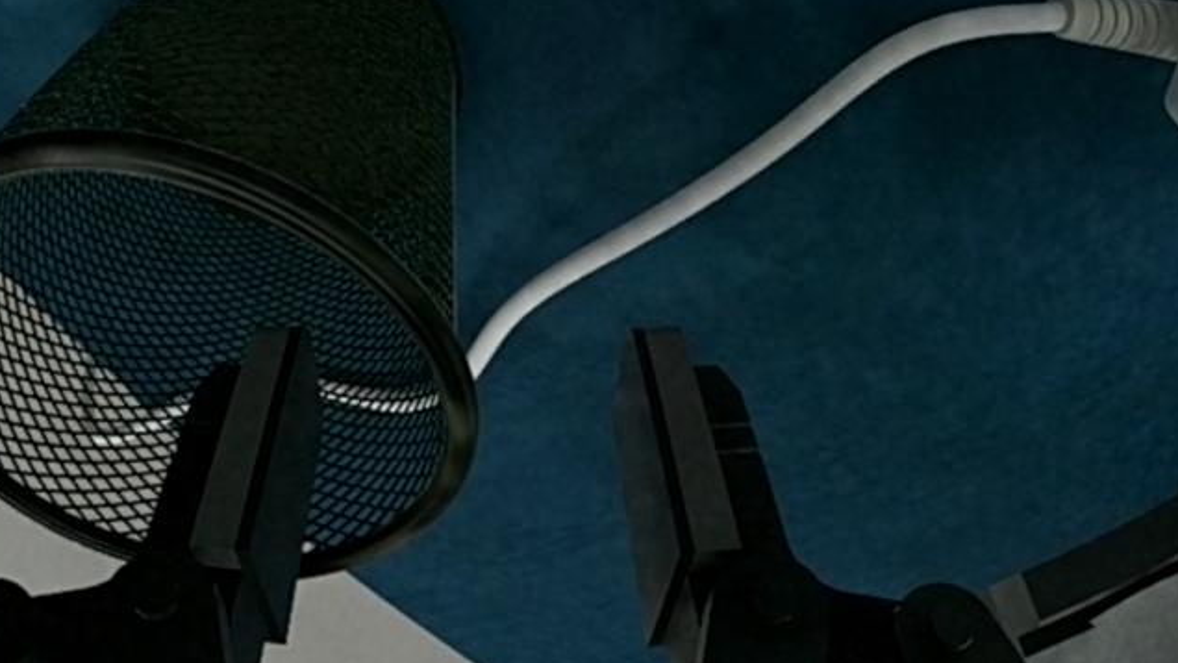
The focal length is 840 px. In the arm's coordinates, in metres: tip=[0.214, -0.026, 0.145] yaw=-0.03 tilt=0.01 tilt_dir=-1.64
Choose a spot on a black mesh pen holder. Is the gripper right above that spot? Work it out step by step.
Black mesh pen holder: pixel (221, 60)
Spot straight below the gripper: (471, 84)
Error right in the picture: about -0.031 m
Error up in the picture: about 0.041 m
Picture right, in the arm's axes = (cos(yaw), sin(yaw)) = (cos(-0.03), sin(-0.03)) = (1.000, -0.030)
Picture up, in the arm's axes = (-sin(yaw), cos(yaw)) = (0.030, 1.000)
Move = error right * picture right + error up * picture up = -0.031 * (1.000, -0.030) + 0.041 * (0.030, 1.000) = (-0.030, 0.042) m
Target = tip + move = (0.214, -0.026) + (-0.030, 0.042) = (0.184, 0.016) m
Length of the move = sqrt((-0.030)^2 + 0.042^2) = 0.052 m
Lined up (within 0.02 m)? 0.052 >= 0.02, so no
